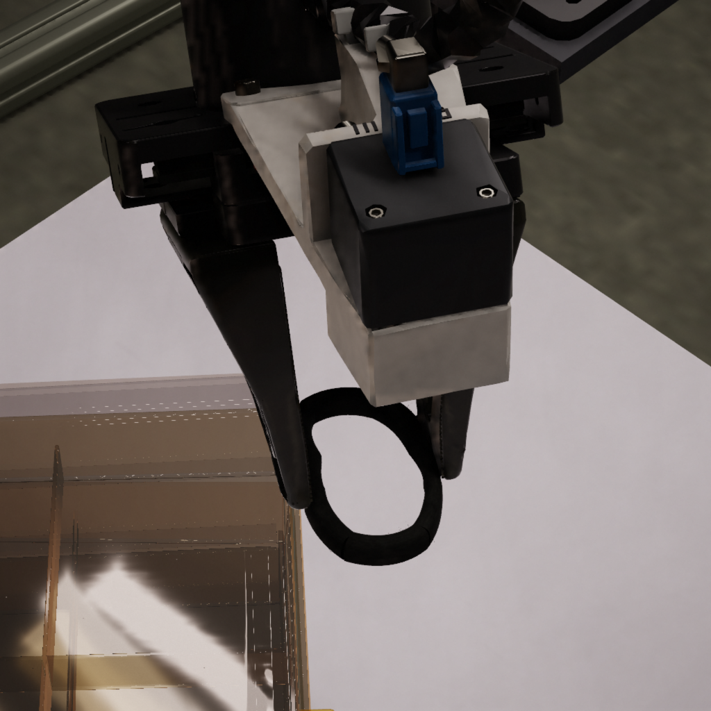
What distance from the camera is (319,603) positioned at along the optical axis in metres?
0.674

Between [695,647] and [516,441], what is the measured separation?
97 millimetres

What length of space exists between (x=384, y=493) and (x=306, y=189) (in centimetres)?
30.1

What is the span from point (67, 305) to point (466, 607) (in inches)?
7.40

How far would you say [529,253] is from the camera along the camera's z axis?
0.777m

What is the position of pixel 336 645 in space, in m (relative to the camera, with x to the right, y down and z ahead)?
(-0.006, 0.091, 0.664)

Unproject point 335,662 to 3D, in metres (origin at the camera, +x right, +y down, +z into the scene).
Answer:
(-0.006, 0.096, 0.660)

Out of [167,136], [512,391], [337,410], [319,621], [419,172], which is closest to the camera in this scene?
[419,172]

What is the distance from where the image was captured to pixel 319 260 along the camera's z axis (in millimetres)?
419

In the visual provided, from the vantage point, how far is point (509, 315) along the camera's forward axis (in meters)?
0.406

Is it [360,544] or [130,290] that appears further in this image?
[130,290]

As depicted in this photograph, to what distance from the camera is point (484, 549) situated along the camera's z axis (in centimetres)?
68.9

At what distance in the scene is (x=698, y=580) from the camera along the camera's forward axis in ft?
2.242

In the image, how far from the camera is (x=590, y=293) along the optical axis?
76.5cm

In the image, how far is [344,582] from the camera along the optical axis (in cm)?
68.0

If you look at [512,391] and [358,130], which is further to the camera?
[512,391]

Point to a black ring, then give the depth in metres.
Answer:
[391,415], 0.530 metres

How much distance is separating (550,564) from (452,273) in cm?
30.5
